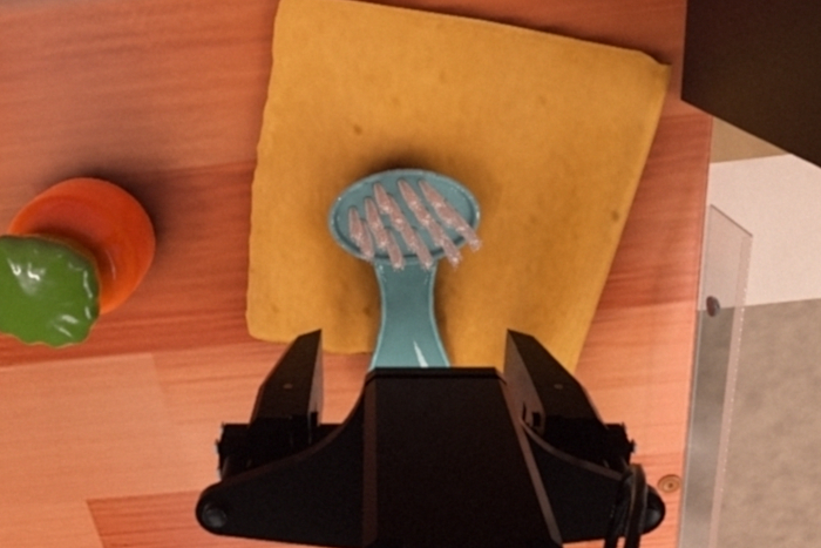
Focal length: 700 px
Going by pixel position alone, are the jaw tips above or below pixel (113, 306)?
below
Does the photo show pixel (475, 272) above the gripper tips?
yes
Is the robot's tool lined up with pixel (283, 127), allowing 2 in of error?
no
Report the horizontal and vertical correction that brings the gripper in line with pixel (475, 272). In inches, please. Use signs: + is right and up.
[+0.8, +0.9]
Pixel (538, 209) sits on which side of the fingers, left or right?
right
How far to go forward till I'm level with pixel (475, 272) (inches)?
0.6
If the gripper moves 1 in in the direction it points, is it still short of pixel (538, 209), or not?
no
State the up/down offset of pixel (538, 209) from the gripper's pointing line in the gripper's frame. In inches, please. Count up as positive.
+1.8
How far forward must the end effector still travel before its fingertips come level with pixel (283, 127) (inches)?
0.7
